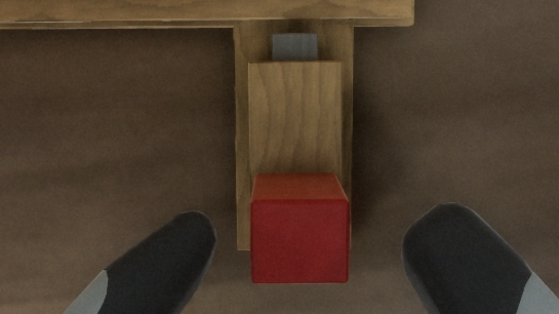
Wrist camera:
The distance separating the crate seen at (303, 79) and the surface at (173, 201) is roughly 5 centimetres.
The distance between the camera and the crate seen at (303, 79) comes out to 13 centimetres.
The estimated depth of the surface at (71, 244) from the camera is 16 centimetres.
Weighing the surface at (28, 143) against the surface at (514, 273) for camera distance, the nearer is the surface at (514, 273).
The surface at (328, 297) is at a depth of 16 centimetres.
